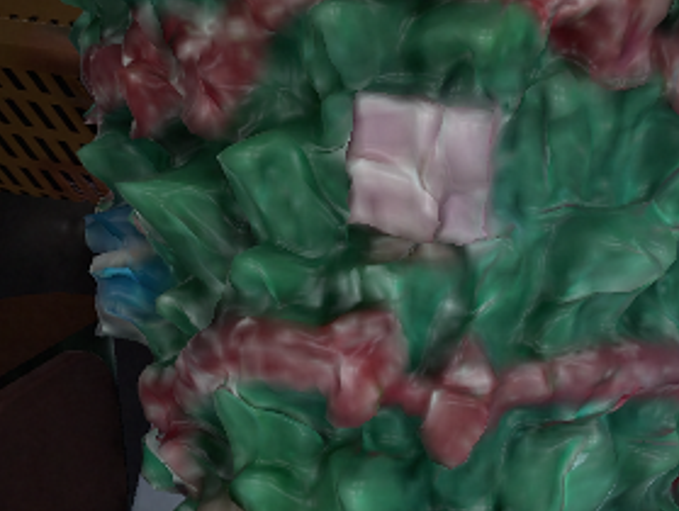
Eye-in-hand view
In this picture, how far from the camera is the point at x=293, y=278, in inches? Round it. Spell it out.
five inches
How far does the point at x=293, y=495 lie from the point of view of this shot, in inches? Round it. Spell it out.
six inches
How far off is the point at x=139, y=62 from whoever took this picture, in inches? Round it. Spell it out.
six inches
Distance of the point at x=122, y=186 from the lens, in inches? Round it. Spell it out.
six inches
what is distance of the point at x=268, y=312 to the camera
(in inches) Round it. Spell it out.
five inches
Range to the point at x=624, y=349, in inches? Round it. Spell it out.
five inches
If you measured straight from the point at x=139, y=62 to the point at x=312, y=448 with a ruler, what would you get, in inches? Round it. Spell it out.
two inches
